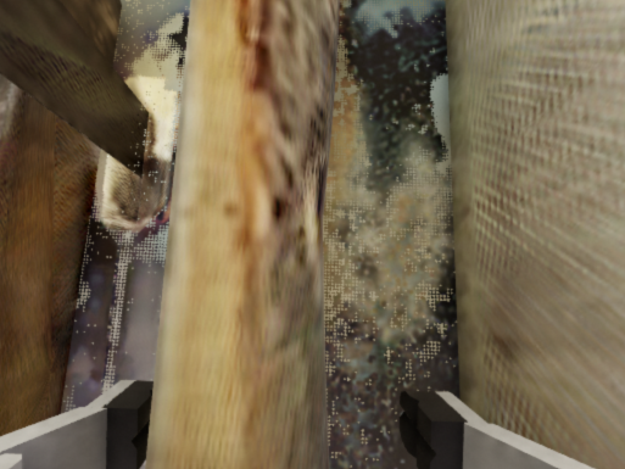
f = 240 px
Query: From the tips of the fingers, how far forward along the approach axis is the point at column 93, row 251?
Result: 7.4 cm.
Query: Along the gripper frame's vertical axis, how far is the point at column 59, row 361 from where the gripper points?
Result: Down by 1.3 cm.
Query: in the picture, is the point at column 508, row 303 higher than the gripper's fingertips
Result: Yes.
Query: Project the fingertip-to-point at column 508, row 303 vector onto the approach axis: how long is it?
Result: 3.5 cm.
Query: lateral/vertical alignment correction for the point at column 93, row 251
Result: Left by 12.6 cm, up by 5.3 cm.
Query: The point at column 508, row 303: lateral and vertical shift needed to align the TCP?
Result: Right by 10.7 cm, up by 2.8 cm.
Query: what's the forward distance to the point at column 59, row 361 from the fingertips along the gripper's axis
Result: 5.9 cm.
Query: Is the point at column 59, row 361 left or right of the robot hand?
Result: Left.
